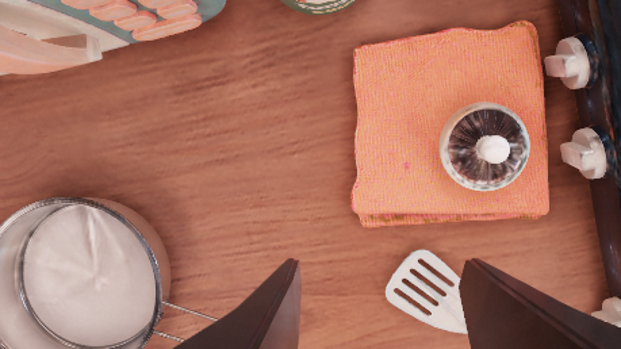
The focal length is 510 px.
distance camera to the round silver cookware @ x=104, y=265	29.8 cm
measured depth of the point at x=360, y=62	28.3 cm
the round silver cookware @ x=104, y=265 lateral displacement relative to the gripper	Left 14.4 cm
